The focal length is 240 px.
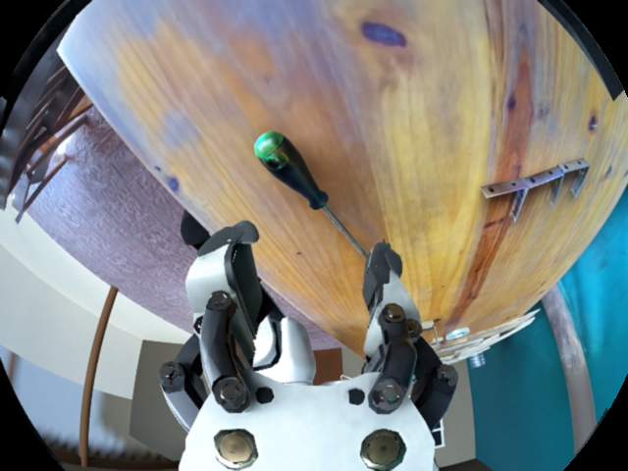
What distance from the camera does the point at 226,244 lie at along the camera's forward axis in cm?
8.8

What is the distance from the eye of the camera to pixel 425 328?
539mm

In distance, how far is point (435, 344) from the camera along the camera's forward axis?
70.7 cm

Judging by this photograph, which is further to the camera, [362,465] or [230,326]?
[230,326]

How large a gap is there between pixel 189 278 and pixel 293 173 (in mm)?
107

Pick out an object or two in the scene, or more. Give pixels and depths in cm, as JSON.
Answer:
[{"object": "pale wooden board", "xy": [515, 330], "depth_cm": 81.3}, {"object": "angle bracket", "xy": [505, 185], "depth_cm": 18.4}]

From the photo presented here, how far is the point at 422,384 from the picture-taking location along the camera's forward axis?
68mm

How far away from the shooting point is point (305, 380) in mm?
567

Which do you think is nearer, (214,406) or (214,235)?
(214,406)

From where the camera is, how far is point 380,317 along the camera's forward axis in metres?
0.081

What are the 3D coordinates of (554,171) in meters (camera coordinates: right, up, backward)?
(0.272, 0.073, -0.160)

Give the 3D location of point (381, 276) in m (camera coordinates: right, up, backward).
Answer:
(0.031, -0.019, -0.104)

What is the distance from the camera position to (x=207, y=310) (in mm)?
70

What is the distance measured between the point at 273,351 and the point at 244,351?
22.12 inches

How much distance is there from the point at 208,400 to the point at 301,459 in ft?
0.101

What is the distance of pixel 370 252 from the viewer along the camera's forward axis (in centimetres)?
12.1
